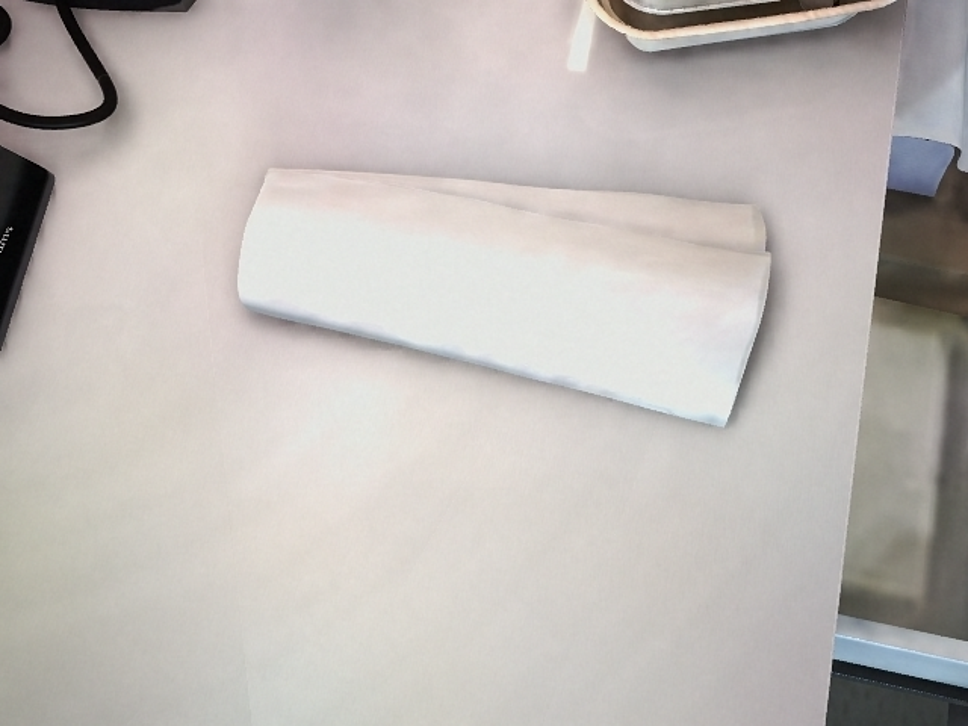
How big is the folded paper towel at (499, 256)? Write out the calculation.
True size ≈ 23.8 cm
Endpoints: (257, 197), (760, 321)
Apparent size = √((760 - 257)² + (321 - 197)²) = 518 px
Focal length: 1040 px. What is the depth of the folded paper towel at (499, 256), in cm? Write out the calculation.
Distance from the camera = focal length × true size / apparent size = 1040 × 23.8 / 518 = 47.8 cm
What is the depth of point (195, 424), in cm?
47.5
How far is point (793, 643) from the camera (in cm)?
43.6
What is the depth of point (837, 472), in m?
0.456
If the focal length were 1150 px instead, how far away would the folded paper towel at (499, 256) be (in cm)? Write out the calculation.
Distance from the camera = focal length × true size / apparent size = 1150 × 23.8 / 518 = 52.8 cm
